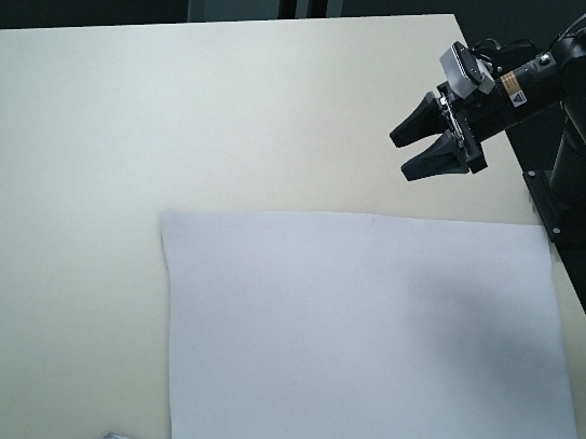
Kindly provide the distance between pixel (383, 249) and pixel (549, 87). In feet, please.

0.9

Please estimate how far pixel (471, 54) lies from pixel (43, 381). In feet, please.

2.0

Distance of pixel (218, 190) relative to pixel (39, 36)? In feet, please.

1.2

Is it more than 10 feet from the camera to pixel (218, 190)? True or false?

False

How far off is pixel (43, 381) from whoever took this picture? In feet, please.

5.3

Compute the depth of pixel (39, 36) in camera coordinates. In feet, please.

6.7

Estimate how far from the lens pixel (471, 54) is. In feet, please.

5.7

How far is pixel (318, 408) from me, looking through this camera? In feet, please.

5.4

